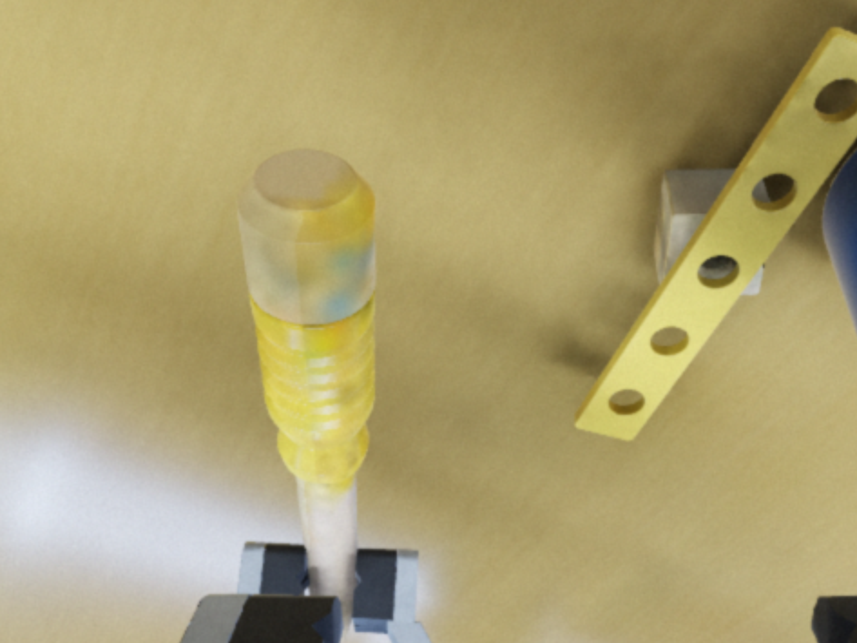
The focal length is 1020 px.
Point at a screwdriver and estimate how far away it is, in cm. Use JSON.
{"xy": [319, 270], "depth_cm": 16.2}
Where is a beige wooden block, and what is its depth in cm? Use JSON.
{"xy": [683, 220], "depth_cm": 29.8}
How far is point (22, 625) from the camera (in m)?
0.51
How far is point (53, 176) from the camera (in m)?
0.32
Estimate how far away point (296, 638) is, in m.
0.10
